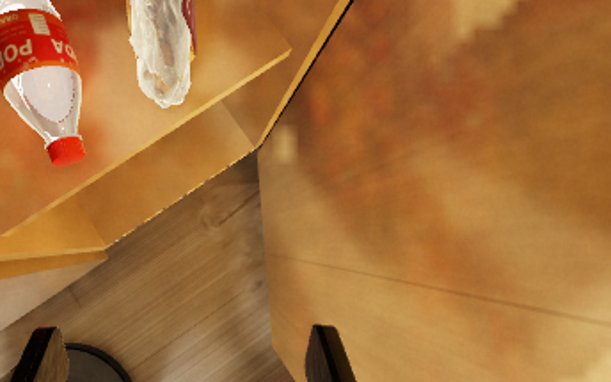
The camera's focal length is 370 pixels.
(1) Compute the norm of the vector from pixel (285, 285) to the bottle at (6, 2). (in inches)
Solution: 19.5 inches
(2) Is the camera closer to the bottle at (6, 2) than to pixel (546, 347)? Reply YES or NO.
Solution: NO
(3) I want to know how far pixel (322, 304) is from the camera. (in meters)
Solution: About 0.413 meters from the camera.
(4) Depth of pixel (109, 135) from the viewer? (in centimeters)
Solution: Approximately 33.4 centimeters.
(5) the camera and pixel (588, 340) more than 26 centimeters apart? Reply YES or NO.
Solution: NO
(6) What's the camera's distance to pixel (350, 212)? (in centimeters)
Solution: It's 32.6 centimeters away.
